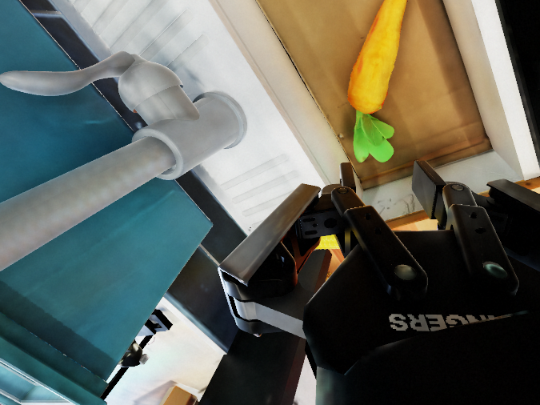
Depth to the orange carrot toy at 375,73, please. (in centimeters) Roughly 19.3 centimeters.
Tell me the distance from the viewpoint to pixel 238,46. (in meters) Roughly 0.180 meters.
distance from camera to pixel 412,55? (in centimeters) Roughly 19.8 centimeters.
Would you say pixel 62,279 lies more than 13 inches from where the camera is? No.
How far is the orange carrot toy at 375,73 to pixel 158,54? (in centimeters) Roughly 18.1 centimeters.
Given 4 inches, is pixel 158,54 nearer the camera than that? No.
